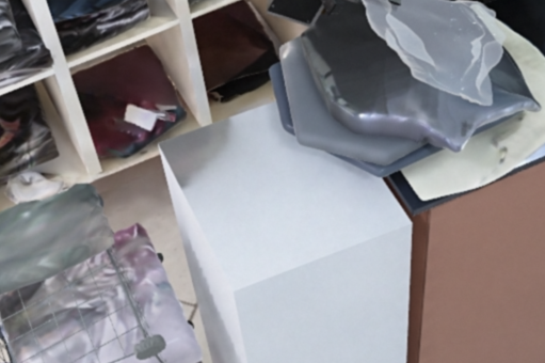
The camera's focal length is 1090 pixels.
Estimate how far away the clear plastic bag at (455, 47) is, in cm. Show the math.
Physical size ≈ 19.0 cm
Opposite edges: (373, 30), (501, 57)
Apparent size = √((501 − 373)² + (57 − 30)²) = 131 px
Depth = focal length × physical size ÷ apparent size = 1090 × 19.0 ÷ 131 = 158.1 cm
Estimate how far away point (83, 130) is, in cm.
262.7
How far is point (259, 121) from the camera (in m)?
1.823
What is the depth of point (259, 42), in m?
2.865
